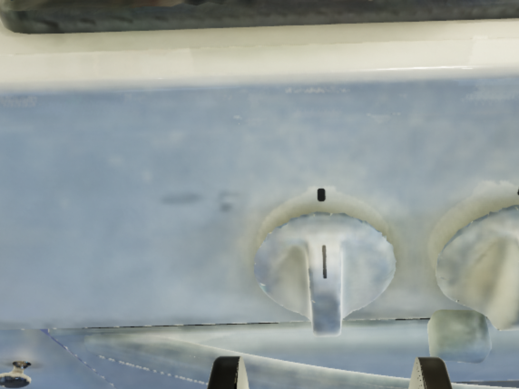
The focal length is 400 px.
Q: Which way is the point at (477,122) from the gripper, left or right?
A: Right
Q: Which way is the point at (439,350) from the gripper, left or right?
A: Right
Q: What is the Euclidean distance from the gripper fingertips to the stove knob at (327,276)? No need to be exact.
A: 4 cm
